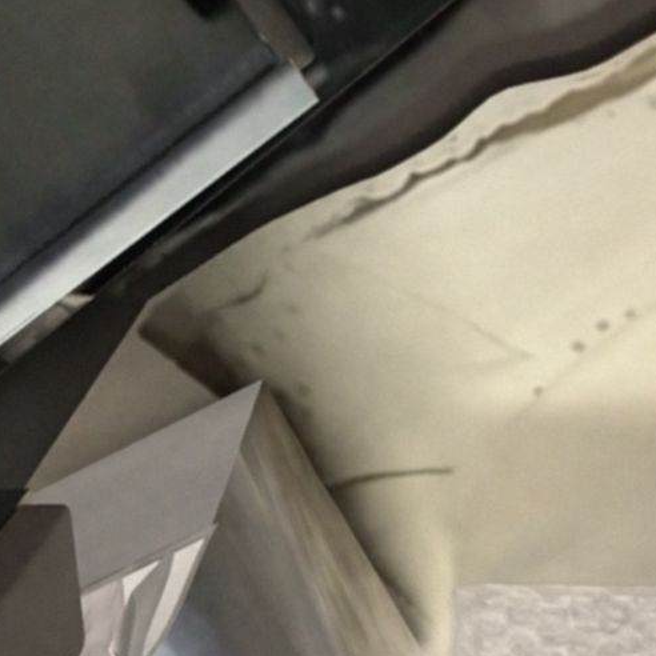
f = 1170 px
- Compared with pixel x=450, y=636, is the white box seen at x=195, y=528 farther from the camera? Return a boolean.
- false
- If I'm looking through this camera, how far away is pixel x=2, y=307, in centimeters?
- around 21.5 centimeters
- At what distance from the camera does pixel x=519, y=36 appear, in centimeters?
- around 29.9 centimeters
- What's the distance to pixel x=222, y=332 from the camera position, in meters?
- around 0.318 meters
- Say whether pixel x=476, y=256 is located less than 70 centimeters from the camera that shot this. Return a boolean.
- true
